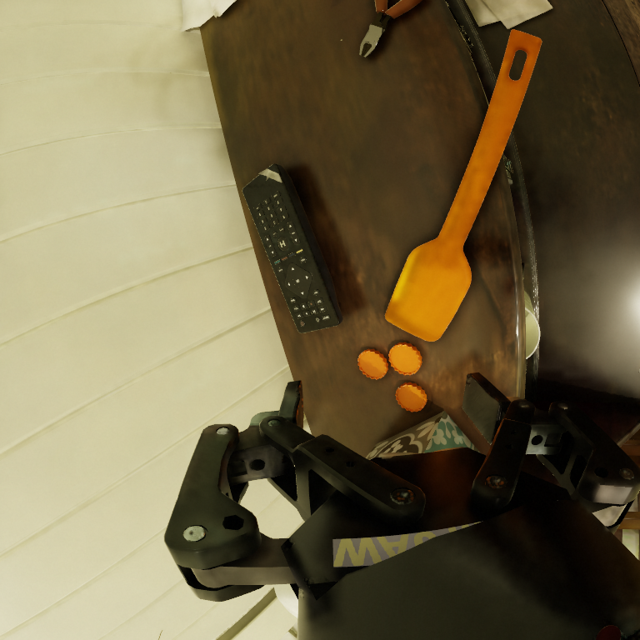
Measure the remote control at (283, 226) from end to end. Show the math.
Real span: about 16.1 cm
Opposite edges: (261, 171), (324, 328)
Span in pixels = sqrt((324 - 261)^2 + (328 - 171)^2) = 169 px
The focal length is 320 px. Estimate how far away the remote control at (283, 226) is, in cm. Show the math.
Distance from the camera = focal length * real span / span in pixels = 320 * 16.1 / 169 = 30.5 cm
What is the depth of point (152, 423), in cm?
28.1
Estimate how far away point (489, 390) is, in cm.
13.2
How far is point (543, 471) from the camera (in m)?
0.323
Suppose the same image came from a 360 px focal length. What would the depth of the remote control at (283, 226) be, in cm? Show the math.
Distance from the camera = focal length * real span / span in pixels = 360 * 16.1 / 169 = 34.3 cm
